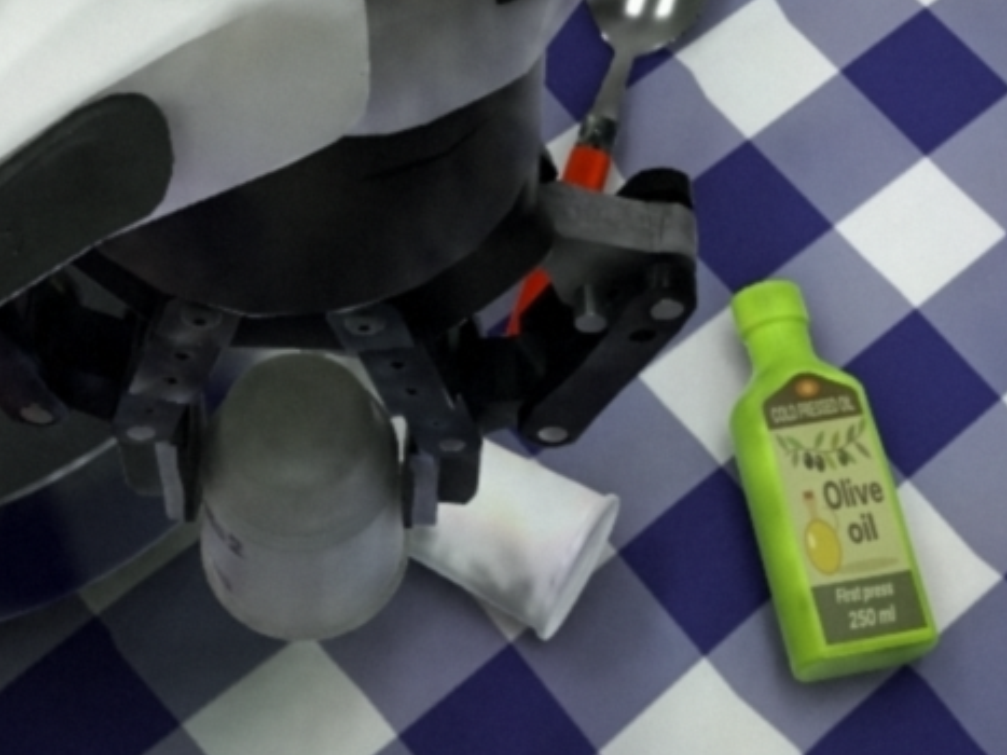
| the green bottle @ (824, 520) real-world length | 12.2 cm |
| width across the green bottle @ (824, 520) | 4.3 cm |
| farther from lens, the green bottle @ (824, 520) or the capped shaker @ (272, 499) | the green bottle |
